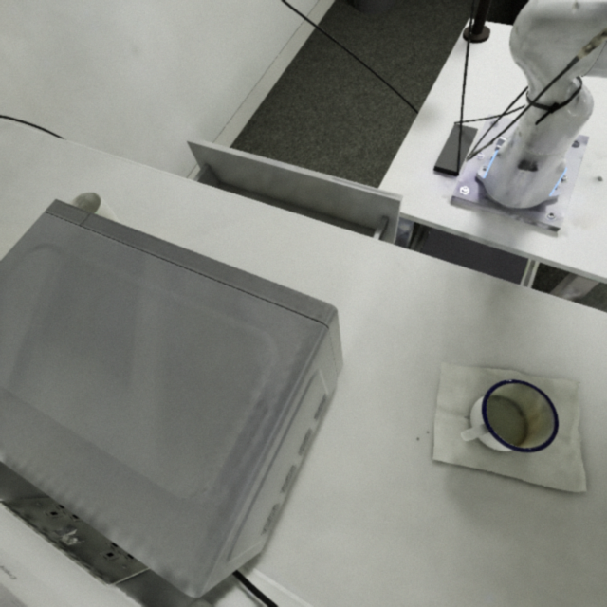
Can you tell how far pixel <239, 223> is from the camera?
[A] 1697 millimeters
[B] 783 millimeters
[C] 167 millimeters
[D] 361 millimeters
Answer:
[B]
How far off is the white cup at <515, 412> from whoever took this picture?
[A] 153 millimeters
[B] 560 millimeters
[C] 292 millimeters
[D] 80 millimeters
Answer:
[B]
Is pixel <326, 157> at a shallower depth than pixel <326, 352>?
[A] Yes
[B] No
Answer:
[B]
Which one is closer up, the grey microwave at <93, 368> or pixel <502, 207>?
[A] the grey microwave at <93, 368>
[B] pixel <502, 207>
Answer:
[A]
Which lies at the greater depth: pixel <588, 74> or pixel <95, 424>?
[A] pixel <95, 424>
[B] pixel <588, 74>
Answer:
[B]
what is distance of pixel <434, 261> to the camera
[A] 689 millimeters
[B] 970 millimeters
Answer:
[A]
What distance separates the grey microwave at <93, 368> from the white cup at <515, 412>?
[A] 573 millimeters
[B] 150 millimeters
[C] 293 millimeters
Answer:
[A]
